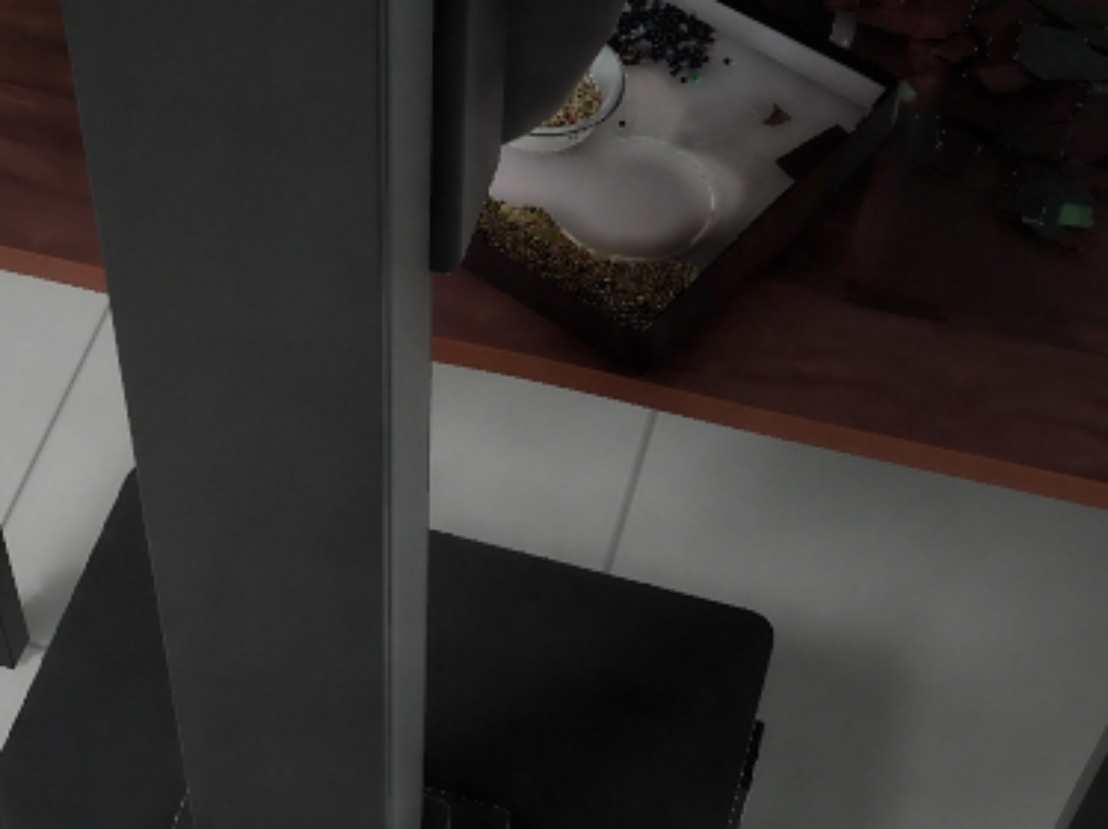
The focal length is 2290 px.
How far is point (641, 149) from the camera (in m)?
1.60
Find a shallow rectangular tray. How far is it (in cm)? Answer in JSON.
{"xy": [679, 182], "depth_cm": 157.9}
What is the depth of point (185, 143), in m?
1.03
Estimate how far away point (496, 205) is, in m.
1.57
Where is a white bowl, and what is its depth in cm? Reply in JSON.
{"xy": [540, 137], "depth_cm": 156.4}
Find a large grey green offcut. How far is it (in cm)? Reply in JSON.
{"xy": [1070, 66], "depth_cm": 161.7}
